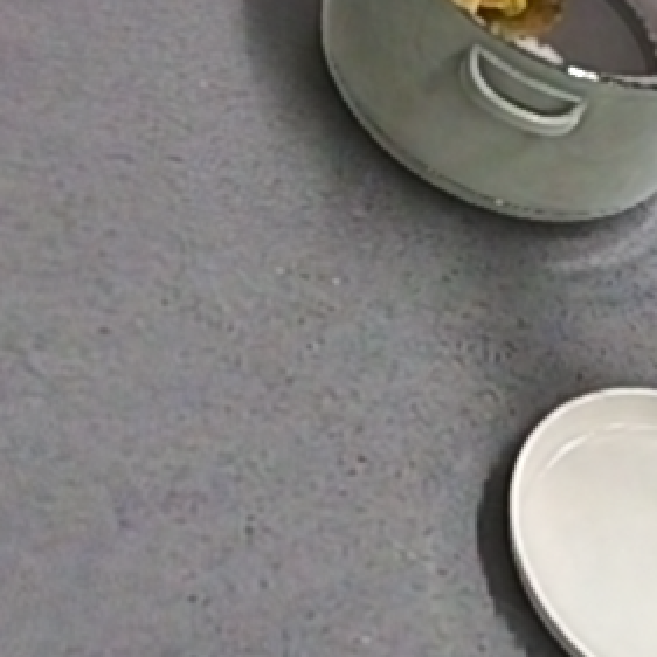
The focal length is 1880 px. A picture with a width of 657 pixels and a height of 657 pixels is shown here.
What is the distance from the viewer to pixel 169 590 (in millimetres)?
911

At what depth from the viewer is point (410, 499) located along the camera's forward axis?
0.989 meters

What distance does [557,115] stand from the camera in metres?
1.040

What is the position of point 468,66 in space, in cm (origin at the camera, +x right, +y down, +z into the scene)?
(7.6, -14.3, 101.8)

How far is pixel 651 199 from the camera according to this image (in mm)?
1188

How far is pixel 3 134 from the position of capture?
1050 millimetres

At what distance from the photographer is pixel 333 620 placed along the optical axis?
93.0 cm

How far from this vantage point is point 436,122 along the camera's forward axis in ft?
3.520

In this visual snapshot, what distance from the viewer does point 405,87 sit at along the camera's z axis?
1.074 meters

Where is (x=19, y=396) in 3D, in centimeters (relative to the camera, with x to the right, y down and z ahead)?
(-15.6, 3.4, 95.0)

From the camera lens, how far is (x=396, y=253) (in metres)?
1.091

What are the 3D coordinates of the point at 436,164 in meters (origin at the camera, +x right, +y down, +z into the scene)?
(0.063, -0.096, 1.093)
